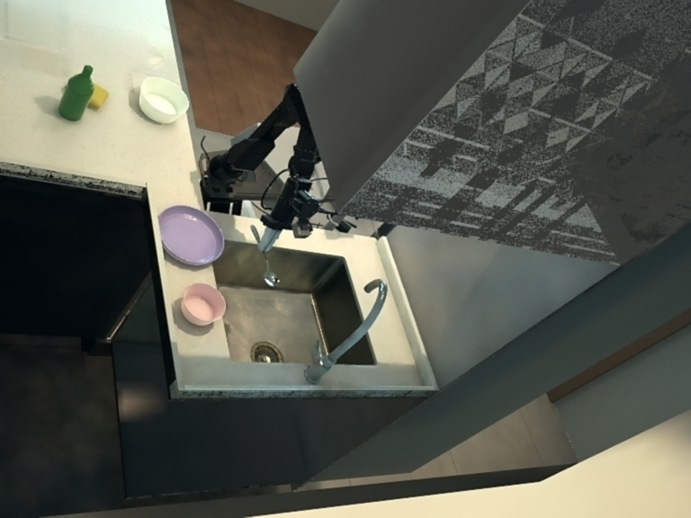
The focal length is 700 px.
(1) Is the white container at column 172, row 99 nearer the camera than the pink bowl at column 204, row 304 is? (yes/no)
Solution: no
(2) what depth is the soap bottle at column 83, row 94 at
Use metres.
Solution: 1.91m
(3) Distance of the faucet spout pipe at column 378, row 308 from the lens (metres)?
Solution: 1.77m
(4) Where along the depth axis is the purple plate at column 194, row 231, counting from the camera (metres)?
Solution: 1.99m
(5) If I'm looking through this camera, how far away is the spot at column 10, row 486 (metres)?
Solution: 2.17m
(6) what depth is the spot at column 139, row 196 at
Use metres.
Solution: 1.96m
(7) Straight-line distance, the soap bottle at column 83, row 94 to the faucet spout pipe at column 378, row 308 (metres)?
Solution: 0.99m
